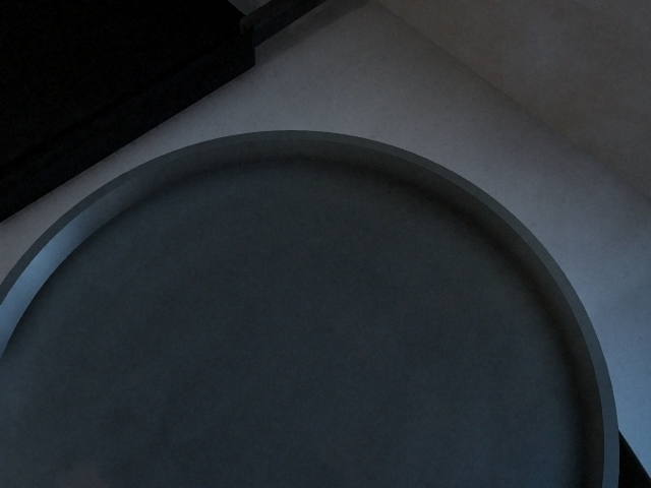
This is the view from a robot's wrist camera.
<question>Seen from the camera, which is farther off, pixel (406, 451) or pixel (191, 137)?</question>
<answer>Pixel (191, 137).</answer>
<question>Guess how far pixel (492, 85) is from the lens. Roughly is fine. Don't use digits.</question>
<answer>Forty-one centimetres.</answer>
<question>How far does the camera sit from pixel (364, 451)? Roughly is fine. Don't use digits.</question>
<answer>Eight centimetres.</answer>
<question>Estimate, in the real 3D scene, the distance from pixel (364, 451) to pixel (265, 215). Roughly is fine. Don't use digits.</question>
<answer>Four centimetres.</answer>
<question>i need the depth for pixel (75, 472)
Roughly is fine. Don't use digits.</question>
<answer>Eight centimetres.</answer>
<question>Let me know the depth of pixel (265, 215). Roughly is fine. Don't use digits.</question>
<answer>Ten centimetres.</answer>
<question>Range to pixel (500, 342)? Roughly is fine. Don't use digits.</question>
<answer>Eight centimetres.</answer>
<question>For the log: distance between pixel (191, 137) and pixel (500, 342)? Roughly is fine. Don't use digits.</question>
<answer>Thirty-three centimetres.</answer>
